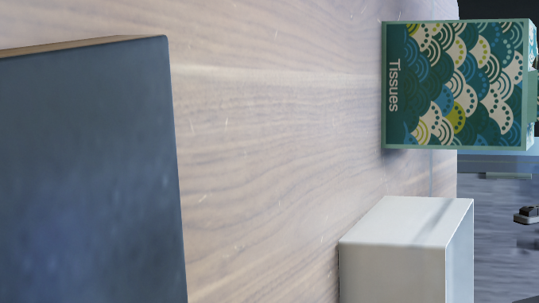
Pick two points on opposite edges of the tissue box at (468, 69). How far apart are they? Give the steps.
True span ≈ 11.1 cm
Opposite edges: (468, 20), (468, 149)
Span in pixels = 149 − 20 = 129 px
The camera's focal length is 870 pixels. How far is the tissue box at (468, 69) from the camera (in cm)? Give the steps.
Depth = focal length × true span ÷ span in pixels = 870 × 11.1 ÷ 129 = 74.9 cm
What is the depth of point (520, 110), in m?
0.741
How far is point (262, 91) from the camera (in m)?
0.491
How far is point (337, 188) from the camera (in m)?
0.645
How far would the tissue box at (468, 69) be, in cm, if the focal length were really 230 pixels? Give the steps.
Depth = focal length × true span ÷ span in pixels = 230 × 11.1 ÷ 129 = 19.8 cm
